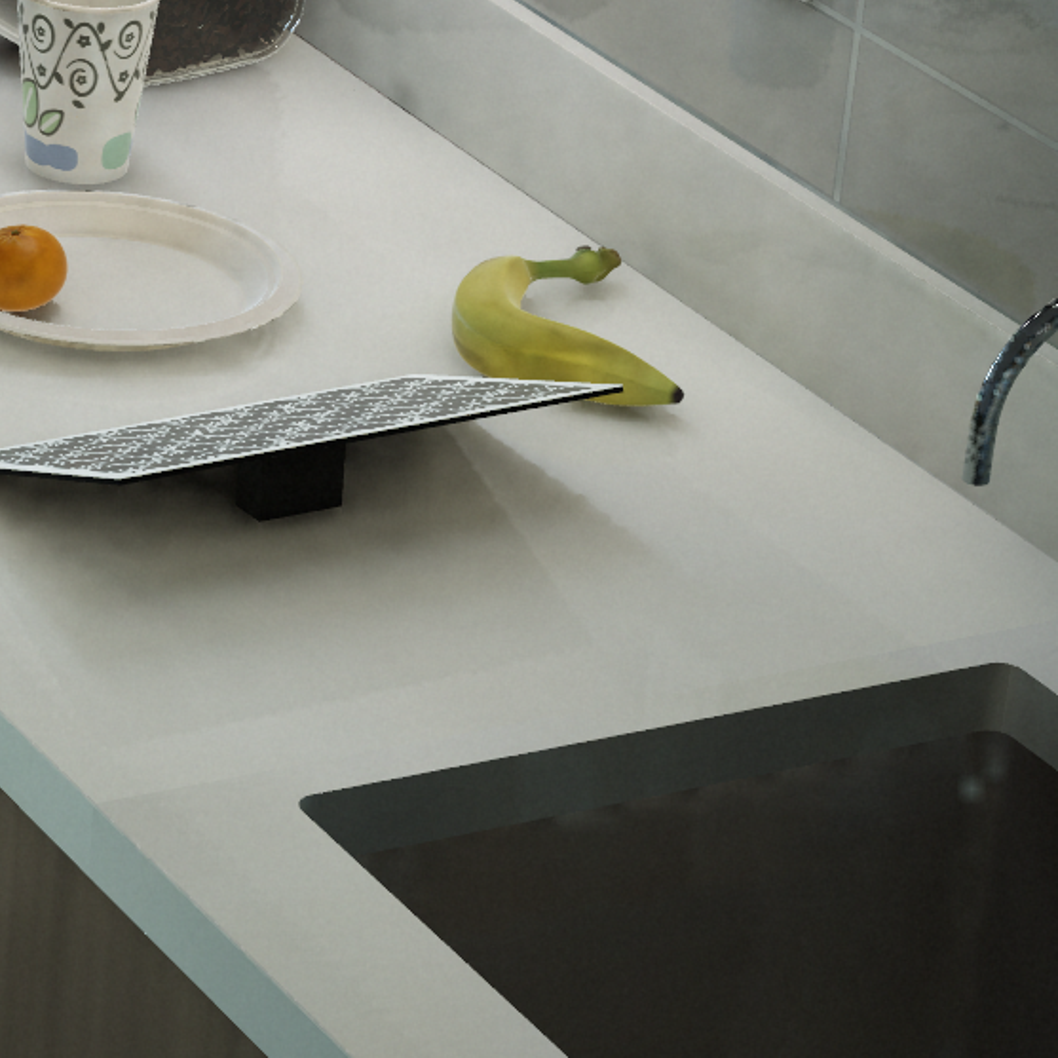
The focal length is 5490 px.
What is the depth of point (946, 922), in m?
2.785
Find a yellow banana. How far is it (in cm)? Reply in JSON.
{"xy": [479, 295], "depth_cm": 303.7}
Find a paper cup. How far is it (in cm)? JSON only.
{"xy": [73, 76], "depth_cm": 319.6}
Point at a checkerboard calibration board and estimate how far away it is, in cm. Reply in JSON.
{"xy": [283, 458], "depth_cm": 281.2}
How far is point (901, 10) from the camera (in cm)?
292.1
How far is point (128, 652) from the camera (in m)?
2.676
